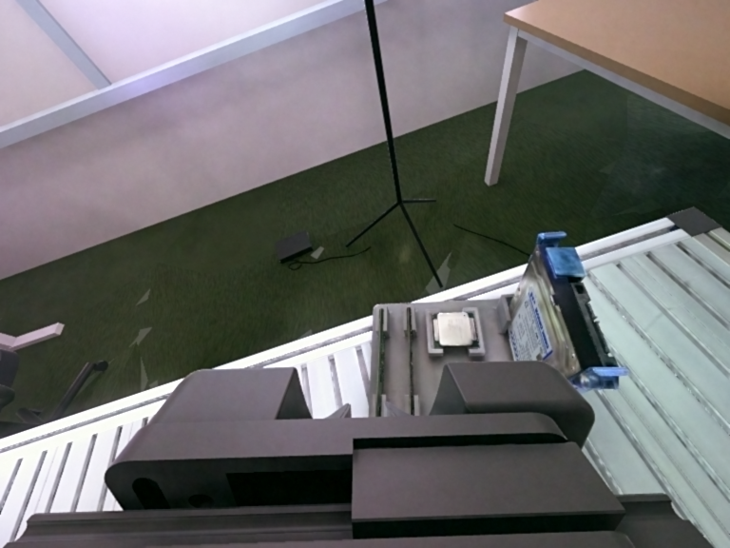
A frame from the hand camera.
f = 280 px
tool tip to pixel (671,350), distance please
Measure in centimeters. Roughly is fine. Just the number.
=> 36
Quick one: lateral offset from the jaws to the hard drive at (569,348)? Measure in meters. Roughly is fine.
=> 0.14 to the right
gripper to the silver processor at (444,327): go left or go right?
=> right
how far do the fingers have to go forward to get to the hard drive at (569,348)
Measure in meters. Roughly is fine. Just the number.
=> 0.04
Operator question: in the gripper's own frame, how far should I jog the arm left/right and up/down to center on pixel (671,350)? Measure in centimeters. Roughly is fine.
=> 33 to the right / 7 down
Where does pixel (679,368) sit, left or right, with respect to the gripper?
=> right
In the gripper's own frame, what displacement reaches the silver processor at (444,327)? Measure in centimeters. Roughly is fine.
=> 10 to the right / 8 down / 18 forward
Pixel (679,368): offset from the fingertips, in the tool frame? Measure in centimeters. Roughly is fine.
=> 33 to the right / 8 down / 11 forward
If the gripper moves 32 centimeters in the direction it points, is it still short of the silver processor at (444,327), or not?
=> no
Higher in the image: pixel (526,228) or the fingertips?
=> pixel (526,228)
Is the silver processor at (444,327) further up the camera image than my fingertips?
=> yes
